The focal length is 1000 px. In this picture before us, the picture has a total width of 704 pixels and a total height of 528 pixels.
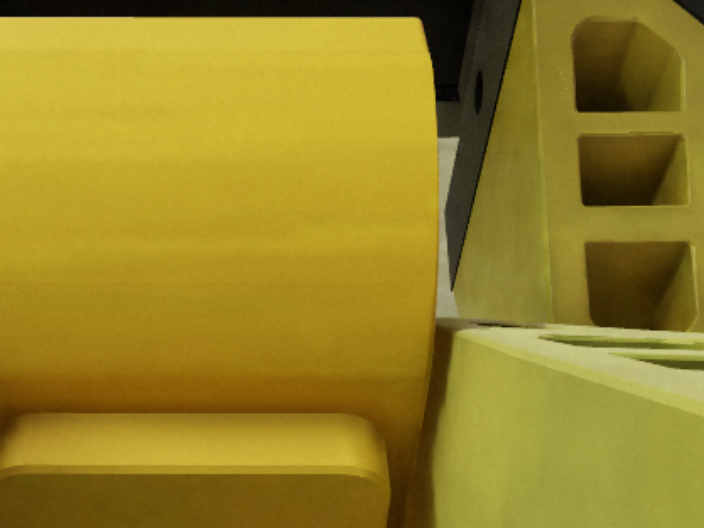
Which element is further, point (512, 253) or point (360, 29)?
point (512, 253)

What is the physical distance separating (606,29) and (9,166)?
6.9 centimetres

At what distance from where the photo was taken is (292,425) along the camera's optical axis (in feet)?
0.216

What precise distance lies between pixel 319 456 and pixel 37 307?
0.79 inches

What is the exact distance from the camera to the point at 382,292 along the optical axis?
63mm

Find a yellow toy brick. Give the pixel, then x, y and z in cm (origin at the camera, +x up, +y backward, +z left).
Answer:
(260, 387), at (-0.8, -6.5, 0.6)

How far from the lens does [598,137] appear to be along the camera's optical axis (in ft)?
0.336

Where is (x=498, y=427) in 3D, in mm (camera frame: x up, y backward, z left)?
(-9, -53, -8)

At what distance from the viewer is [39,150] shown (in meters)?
0.061

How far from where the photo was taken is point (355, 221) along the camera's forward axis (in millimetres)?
62

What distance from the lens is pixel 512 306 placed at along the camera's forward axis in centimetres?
11.2

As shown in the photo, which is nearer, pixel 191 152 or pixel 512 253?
pixel 191 152

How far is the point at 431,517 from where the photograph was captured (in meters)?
0.070

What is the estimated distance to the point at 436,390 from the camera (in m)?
0.069

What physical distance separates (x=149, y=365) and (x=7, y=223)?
1.3 cm

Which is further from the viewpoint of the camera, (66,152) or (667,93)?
(667,93)

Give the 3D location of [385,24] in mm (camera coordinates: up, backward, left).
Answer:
(16, -68, -2)

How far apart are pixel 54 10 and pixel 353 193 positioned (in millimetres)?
89
